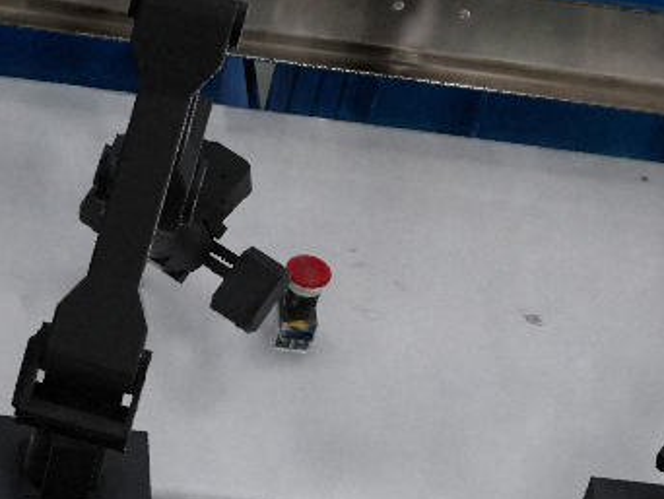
the red button at (288, 315) z distance from camera - 3.1 m
the spot at (569, 121) compared to the spot at (336, 224), nearer - the spot at (336, 224)
range to the spot at (142, 344) - 2.7 m
straight-line distance the spot at (14, 251) to the spot at (433, 480) - 0.4 m
the spot at (433, 480) distance to camera - 3.1 m
distance camera to the spot at (14, 251) - 3.2 m
